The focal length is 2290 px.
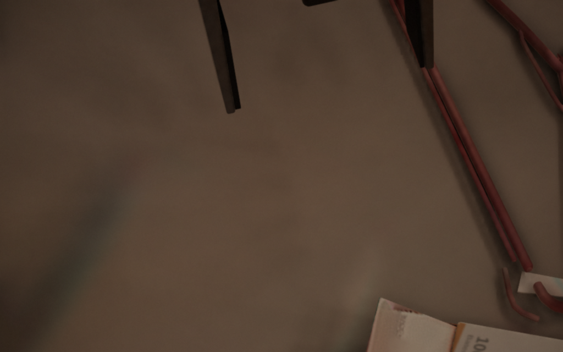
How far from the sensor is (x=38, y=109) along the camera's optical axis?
4.002 feet

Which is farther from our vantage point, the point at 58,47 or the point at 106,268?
the point at 58,47

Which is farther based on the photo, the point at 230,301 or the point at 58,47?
the point at 58,47

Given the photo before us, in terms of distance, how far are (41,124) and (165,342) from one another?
15.9 centimetres

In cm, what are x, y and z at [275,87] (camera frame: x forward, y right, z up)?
(122.8, -0.3, 4.7)

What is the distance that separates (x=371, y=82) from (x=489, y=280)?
14.5 cm

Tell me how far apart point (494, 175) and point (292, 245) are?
0.374 ft

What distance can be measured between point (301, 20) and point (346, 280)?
0.595ft

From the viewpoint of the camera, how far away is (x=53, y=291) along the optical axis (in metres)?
1.141

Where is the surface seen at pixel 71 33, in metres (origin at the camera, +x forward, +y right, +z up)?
(1.256, -0.115, 0.078)

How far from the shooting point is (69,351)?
1.118m

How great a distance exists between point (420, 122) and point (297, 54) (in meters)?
0.082

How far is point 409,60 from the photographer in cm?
124.0

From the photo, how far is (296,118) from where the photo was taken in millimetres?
1214

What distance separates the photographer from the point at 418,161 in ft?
3.917

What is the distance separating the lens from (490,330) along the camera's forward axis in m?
1.087

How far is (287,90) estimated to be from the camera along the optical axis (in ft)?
4.025

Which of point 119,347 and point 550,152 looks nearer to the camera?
point 119,347

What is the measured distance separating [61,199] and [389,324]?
20.5 cm

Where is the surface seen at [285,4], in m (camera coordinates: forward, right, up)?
(1.268, 0.002, 0.095)

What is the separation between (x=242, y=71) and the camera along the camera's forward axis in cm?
123.6
